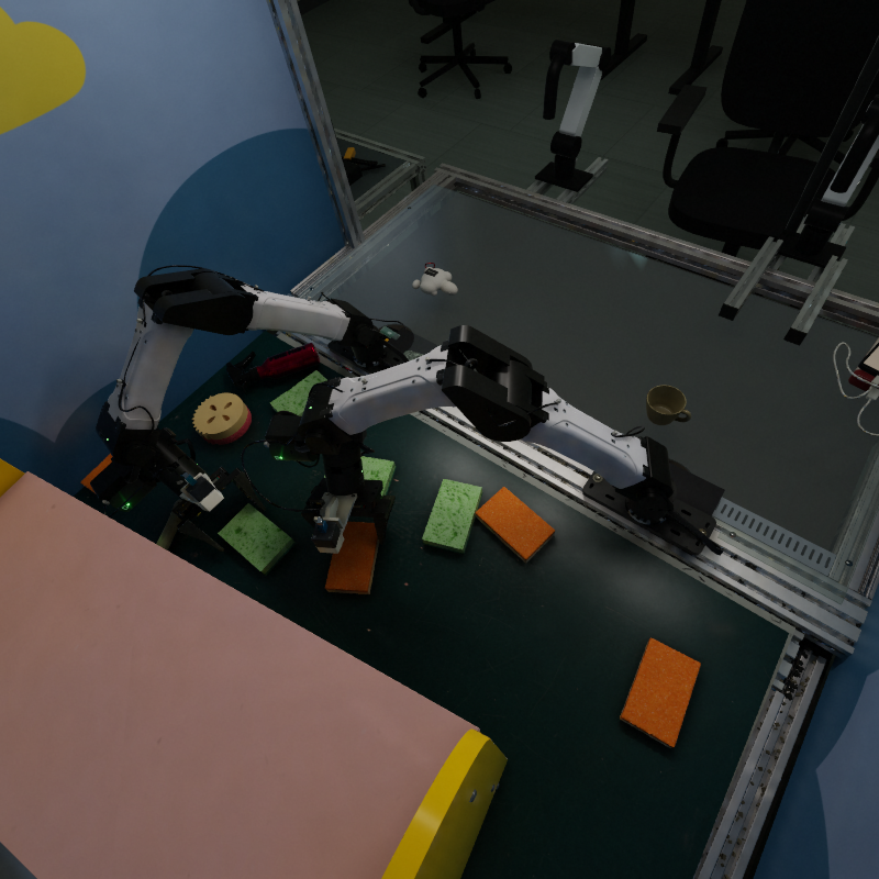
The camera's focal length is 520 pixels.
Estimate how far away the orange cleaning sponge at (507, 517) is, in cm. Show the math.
Physical span ≈ 11.5 cm
Edges: (489, 500), (541, 547)
Span in pixels = √((541 - 489)² + (547 - 500)²) = 70 px
Distance = focal length × physical span / span in pixels = 520 × 11.5 / 70 = 85.4 cm
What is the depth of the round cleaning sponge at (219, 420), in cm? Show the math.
Physical span ≈ 10.0 cm
Edges: (200, 435), (243, 402)
Span in pixels = √((243 - 200)² + (435 - 402)²) = 54 px
Distance = focal length × physical span / span in pixels = 520 × 10.0 / 54 = 96.3 cm
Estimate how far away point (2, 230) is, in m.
0.75
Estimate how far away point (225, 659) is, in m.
0.38
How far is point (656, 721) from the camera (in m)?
0.66
